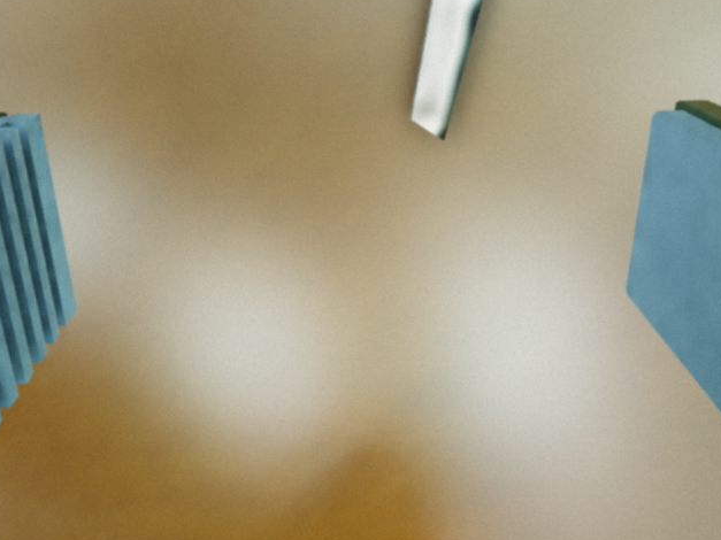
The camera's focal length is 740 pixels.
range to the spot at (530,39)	6 in
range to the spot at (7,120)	3 in
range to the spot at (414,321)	8 in
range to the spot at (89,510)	10 in
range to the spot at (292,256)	7 in
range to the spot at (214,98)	6 in
